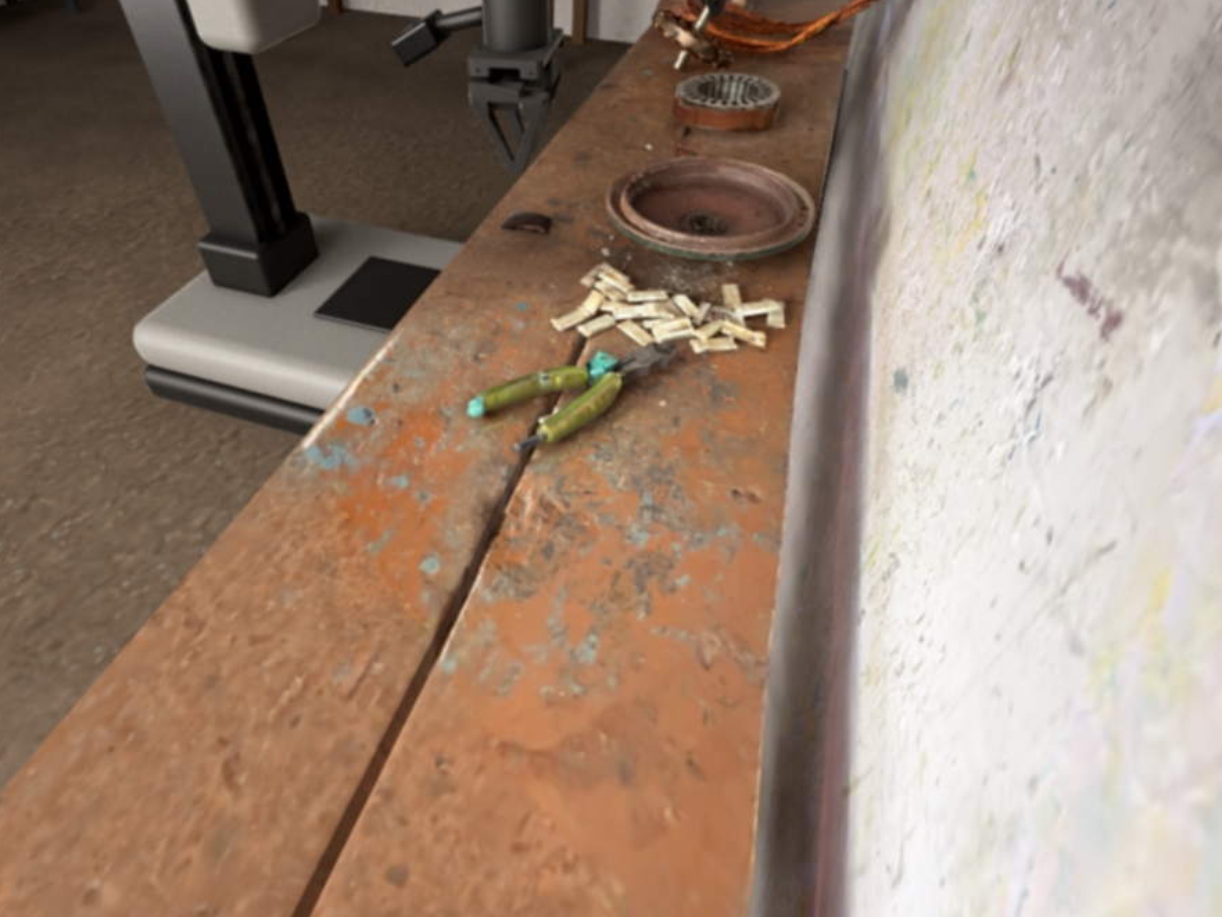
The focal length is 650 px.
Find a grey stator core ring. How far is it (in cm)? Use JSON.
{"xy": [753, 103], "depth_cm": 84.3}
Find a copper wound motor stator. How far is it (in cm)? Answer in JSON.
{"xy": [703, 45], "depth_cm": 93.3}
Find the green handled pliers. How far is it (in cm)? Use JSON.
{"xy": [644, 361], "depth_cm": 52.5}
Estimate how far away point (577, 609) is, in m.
0.391
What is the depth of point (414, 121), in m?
2.146
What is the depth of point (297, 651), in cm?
37.2
